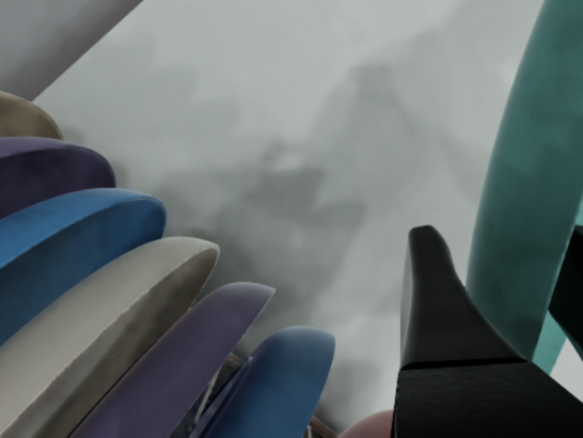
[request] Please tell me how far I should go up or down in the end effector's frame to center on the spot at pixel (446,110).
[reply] down 43 mm
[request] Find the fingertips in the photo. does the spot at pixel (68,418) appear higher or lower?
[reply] lower
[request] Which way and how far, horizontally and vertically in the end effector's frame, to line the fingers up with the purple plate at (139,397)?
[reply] left 97 mm and down 57 mm
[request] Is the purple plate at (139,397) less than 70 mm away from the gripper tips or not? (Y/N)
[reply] N
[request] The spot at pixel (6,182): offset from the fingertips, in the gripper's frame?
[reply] left 184 mm, down 30 mm and forward 104 mm
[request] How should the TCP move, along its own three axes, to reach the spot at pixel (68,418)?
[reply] left 190 mm, down 185 mm and forward 102 mm
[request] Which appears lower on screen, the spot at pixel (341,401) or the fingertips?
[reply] the spot at pixel (341,401)
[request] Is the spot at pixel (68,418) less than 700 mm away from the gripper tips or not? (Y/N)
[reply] Y
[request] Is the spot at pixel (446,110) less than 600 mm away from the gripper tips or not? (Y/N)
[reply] Y
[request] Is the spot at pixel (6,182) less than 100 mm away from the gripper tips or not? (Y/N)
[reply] N
